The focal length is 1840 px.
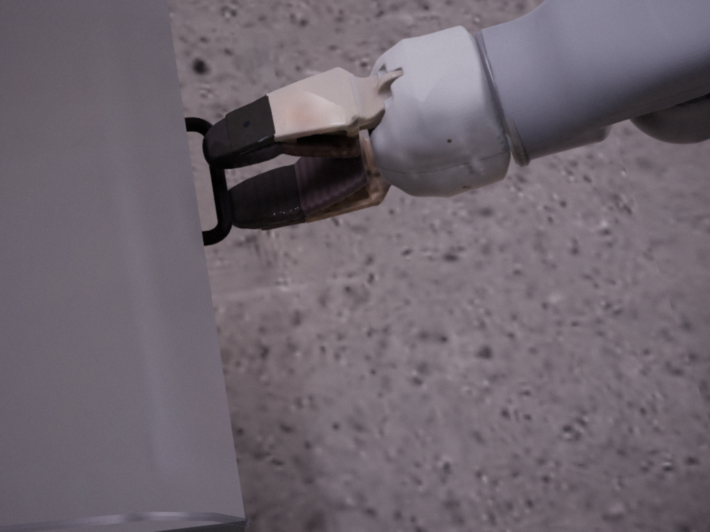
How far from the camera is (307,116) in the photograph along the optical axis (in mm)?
1022

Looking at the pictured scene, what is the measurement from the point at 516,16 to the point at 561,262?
1.202 feet

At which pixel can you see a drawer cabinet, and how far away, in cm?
(222,223), 104.3 cm

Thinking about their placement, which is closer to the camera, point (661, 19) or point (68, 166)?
point (68, 166)

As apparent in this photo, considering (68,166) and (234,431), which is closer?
(68,166)

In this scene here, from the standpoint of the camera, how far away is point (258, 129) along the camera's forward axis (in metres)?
1.026

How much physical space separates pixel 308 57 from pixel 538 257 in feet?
1.211

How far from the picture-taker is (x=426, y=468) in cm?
180.3

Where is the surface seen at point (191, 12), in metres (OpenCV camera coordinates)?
(-0.190, -0.295, 2.144)

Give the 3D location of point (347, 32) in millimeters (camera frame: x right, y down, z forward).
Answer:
(-8, -273, 2149)

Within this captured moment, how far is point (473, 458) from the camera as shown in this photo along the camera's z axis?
1.815 m

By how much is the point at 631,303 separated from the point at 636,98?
0.971 metres

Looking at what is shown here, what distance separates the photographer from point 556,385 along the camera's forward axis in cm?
187.7

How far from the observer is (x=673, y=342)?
6.312ft

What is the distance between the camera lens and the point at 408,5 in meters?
2.186

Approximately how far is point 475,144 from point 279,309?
0.902 metres

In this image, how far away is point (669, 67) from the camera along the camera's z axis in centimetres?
98.1

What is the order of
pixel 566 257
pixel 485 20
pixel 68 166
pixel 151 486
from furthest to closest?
pixel 485 20, pixel 566 257, pixel 68 166, pixel 151 486
